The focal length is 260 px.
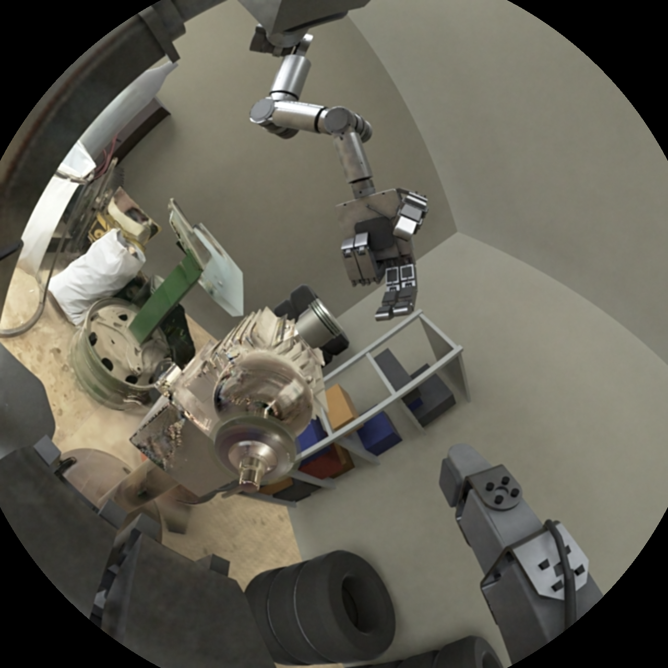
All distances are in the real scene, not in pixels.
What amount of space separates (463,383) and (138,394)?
2.039m

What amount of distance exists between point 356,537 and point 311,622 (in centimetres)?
93.1

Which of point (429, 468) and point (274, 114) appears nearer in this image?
point (274, 114)

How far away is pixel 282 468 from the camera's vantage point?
0.258 meters

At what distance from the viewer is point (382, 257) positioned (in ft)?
1.515

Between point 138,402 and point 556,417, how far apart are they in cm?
275.3

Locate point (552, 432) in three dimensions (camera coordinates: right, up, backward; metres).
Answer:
(1.476, -0.668, -1.223)

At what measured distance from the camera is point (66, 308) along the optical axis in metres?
0.957

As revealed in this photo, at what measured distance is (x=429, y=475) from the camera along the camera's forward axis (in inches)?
61.29

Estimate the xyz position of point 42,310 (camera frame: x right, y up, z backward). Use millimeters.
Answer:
(-1689, 137, -800)

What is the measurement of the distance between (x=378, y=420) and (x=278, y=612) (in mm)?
1441

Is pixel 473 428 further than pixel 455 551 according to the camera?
Yes

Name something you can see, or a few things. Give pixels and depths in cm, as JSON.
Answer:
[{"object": "silver metal engine piston", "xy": [323, 328], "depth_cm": 39.0}, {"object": "white sack", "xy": [97, 265], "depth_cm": 102.3}, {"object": "finned motor", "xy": [271, 360], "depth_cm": 32.4}]

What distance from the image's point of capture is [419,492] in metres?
1.509

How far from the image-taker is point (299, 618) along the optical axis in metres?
0.654

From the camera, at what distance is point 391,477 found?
5.547 feet

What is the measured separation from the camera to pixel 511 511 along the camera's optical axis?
0.224 ft

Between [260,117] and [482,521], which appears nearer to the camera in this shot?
[482,521]
